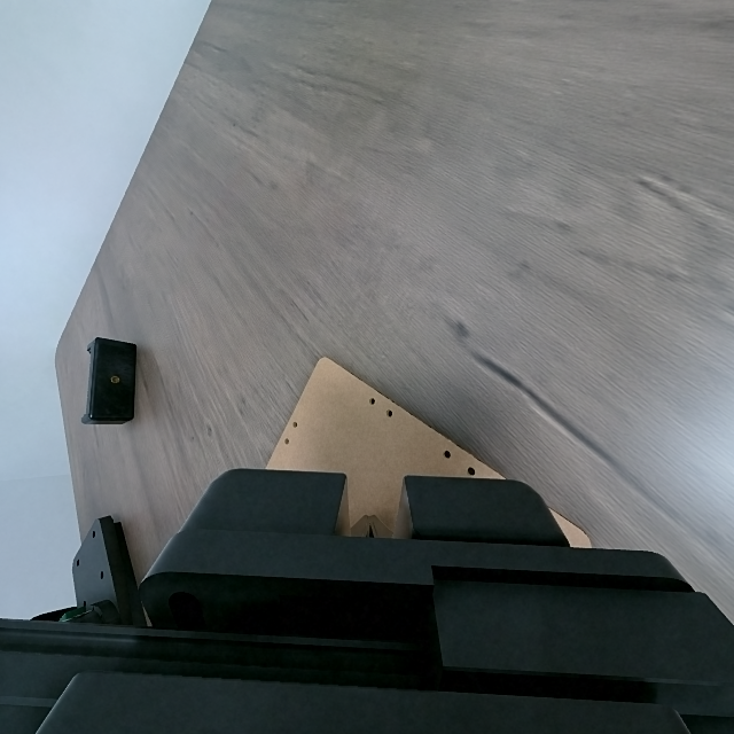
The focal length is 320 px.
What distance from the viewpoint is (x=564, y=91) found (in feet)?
0.45

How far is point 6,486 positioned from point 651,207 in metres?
0.94

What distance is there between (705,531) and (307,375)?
177 mm

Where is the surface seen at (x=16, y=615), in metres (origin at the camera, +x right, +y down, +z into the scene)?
(-0.524, 0.371, 0.472)

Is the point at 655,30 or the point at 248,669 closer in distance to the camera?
the point at 248,669

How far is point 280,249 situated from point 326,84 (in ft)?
0.41

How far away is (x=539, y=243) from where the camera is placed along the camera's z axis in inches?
5.27

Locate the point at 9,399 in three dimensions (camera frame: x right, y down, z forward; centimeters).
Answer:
(-58.1, 5.3, 51.3)

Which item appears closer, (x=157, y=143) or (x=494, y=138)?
(x=494, y=138)

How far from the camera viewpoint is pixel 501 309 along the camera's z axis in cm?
13.8

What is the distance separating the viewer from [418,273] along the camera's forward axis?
16.4cm

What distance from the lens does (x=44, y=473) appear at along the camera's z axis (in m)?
0.63

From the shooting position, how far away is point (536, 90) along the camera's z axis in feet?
0.47

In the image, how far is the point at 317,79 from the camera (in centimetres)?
23.7

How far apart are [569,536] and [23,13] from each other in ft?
2.01

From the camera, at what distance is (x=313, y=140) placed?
0.747 ft

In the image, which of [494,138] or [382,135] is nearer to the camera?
[494,138]
